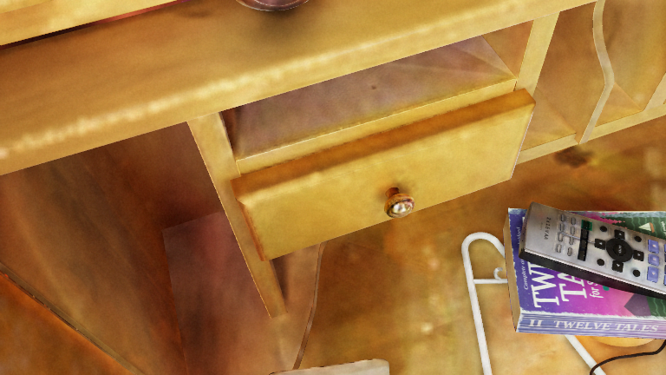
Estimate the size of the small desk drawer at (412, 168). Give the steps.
True size ≈ 20.2 cm
Edge pixels: (245, 221), (526, 133)
Size in pixels = √((526 − 245)² + (221 − 133)²) = 294 px
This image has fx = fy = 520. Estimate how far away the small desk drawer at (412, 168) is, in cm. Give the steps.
Depth = focal length × true size / size in pixels = 520 × 20.2 / 294 = 35.7 cm
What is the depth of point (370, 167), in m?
0.335
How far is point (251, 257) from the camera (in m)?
0.408
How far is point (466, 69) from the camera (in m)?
0.355
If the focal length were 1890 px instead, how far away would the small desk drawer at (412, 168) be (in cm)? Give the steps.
Depth = focal length × true size / size in pixels = 1890 × 20.2 / 294 = 129.9 cm
